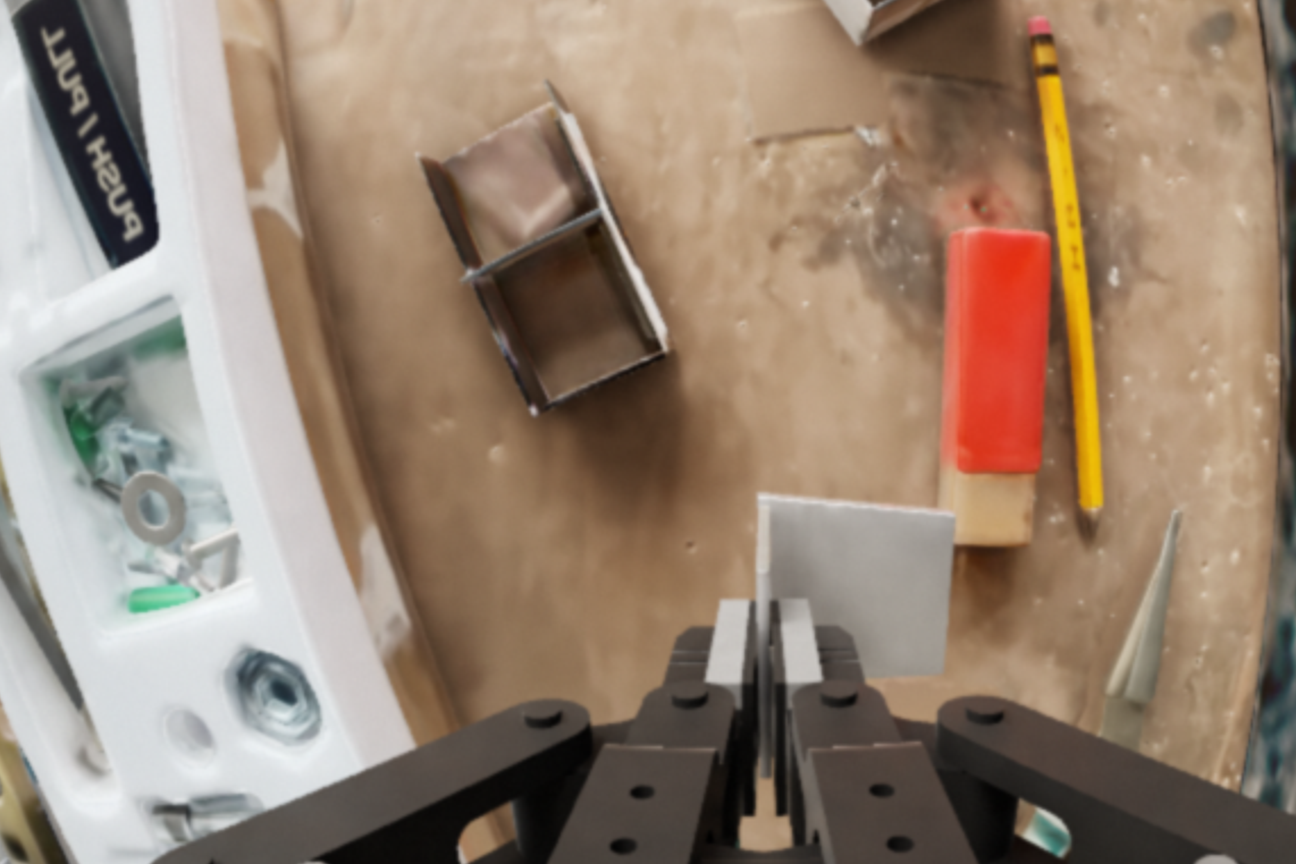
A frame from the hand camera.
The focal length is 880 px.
<question>How much distance lies between the yellow pencil at (1049, 78) and the red block at (1015, 343), point to point? Round it.</question>
<answer>9 centimetres</answer>
<question>What's the depth to the yellow pencil at (1049, 78)? Round it.</question>
<answer>24 centimetres</answer>
<question>Tell me the actual length of the red block at (1015, 343). Round it.</question>
<answer>9 centimetres</answer>
